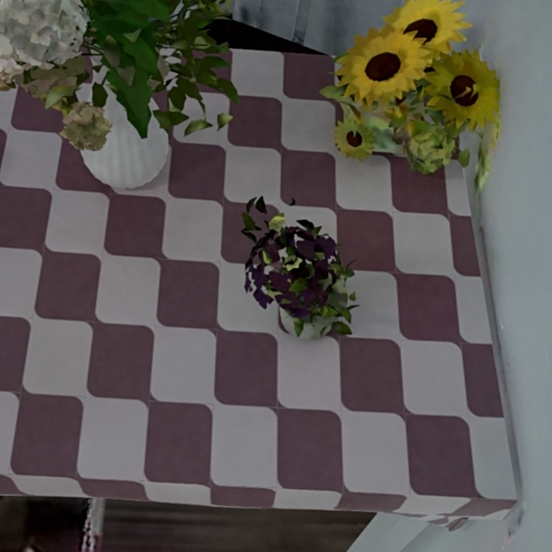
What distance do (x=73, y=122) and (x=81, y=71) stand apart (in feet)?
0.21

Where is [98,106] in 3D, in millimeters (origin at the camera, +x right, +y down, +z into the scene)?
(-173, -166, 807)

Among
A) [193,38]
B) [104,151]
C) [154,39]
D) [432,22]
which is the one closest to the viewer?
[154,39]

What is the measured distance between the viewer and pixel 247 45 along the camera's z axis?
1523 millimetres

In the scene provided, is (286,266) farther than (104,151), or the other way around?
(104,151)

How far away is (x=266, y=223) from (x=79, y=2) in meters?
0.28

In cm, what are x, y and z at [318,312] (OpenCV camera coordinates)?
(4.5, 3.9, 88.1)

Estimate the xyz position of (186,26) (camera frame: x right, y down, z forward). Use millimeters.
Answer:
(-87, -242, 806)

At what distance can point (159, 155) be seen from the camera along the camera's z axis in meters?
0.98

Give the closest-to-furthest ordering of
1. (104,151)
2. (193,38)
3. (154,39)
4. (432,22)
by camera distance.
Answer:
(154,39)
(193,38)
(104,151)
(432,22)

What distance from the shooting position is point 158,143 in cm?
96.8

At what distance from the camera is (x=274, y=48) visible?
1.52 metres

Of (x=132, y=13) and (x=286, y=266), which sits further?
(x=286, y=266)

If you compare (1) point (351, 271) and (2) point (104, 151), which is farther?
(2) point (104, 151)

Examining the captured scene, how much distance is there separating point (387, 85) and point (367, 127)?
0.06 meters

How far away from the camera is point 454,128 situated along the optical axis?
100.1 cm

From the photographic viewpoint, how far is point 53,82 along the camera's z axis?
78.3 centimetres

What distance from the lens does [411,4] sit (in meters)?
1.03

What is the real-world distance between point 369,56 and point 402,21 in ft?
0.23

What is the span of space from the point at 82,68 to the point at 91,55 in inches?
1.37

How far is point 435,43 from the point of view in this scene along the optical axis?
0.98 meters

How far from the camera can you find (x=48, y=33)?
718mm

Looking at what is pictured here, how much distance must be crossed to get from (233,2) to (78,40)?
2.704 ft
